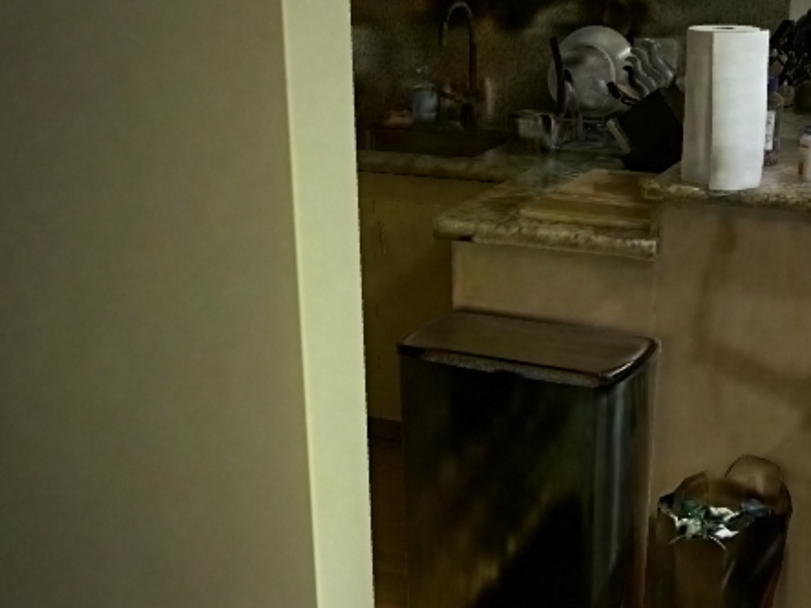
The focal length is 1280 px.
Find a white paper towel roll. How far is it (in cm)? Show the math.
Location: (716, 145)
Edge pixels: (721, 189), (729, 25)
Apparent size = √((729 − 721)² + (189 − 25)²) = 164 px
Real size ≈ 29.8 cm
Depth = focal length × real size ÷ apparent size = 1280 × 29.8 ÷ 164 = 232.6 cm
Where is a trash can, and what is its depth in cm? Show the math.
Location: (514, 503)
Edge pixels: (403, 484), (649, 499)
Apparent size = √((649 − 403)² + (499 − 484)²) = 246 px
Real size ≈ 51.1 cm
Depth = focal length × real size ÷ apparent size = 1280 × 51.1 ÷ 246 = 265.9 cm
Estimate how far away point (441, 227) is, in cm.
266.8
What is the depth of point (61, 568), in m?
1.605
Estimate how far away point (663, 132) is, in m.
2.988
